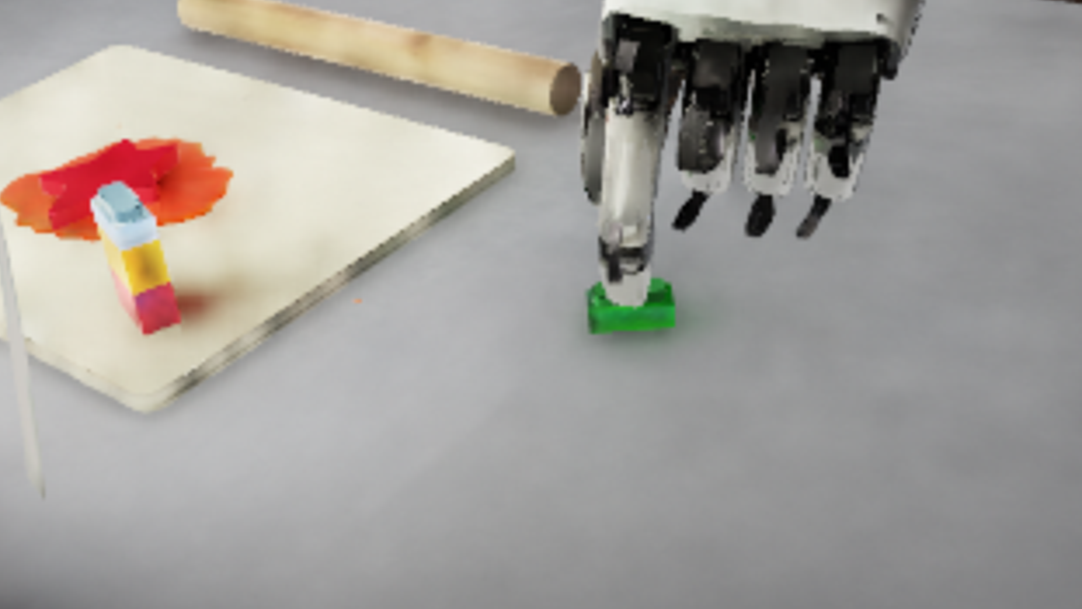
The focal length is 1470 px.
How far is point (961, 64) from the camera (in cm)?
69.7
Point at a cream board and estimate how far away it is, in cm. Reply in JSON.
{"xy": [266, 241], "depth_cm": 63.0}
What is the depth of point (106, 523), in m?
0.50
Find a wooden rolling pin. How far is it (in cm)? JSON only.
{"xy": [224, 15], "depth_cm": 84.3}
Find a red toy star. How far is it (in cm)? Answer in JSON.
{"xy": [140, 161], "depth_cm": 68.5}
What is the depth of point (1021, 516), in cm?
43.7
